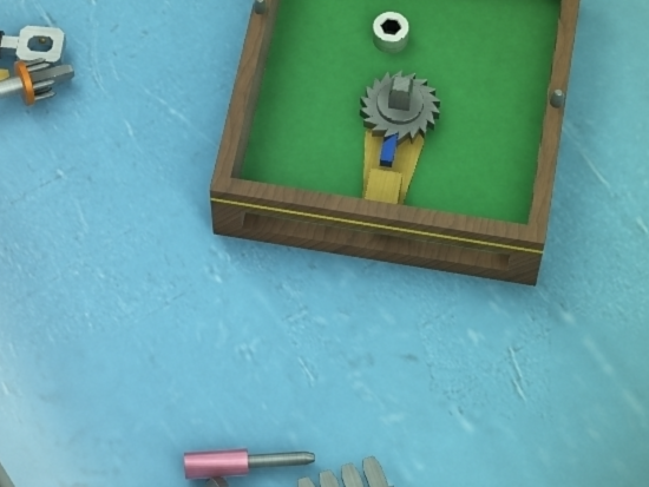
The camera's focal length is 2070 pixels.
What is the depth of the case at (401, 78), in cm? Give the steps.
Actual size ≈ 14.9 cm
Edge pixels: (242, 53), (565, 104)
Size in pixels = sqrt((565 - 242)^2 + (104 - 53)^2) = 327 px
Distance = focal length * actual size / size in pixels = 2070 * 14.9 / 327 = 94.3 cm
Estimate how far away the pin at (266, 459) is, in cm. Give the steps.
Actual size ≈ 5.7 cm
Edge pixels: (184, 465), (314, 457)
Size in pixels = sqrt((314 - 184)^2 + (465 - 457)^2) = 130 px
Distance = focal length * actual size / size in pixels = 2070 * 5.7 / 130 = 90.8 cm
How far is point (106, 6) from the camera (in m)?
1.021
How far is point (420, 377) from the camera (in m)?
0.923
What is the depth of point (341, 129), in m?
0.970
